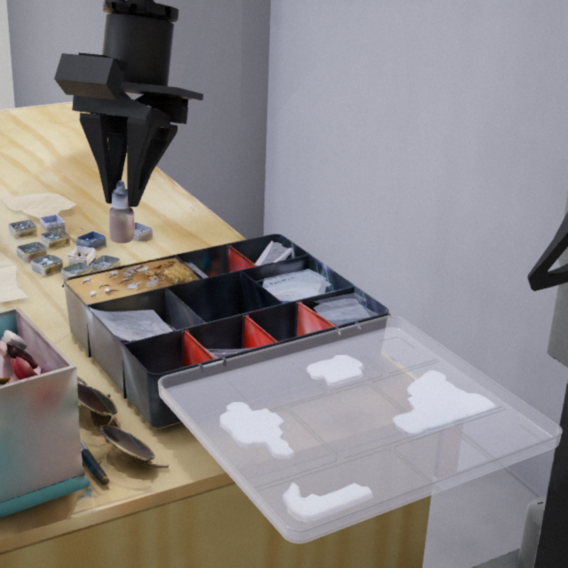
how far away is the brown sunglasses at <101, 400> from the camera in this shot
2.6 feet
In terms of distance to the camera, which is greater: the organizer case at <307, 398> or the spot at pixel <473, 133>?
the spot at pixel <473, 133>
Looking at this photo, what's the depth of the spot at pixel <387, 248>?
8.6 feet
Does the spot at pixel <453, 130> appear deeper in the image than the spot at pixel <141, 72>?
yes
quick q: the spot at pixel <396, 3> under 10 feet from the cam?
yes
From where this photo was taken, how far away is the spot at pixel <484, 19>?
7.0 feet
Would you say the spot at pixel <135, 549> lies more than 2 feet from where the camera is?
yes
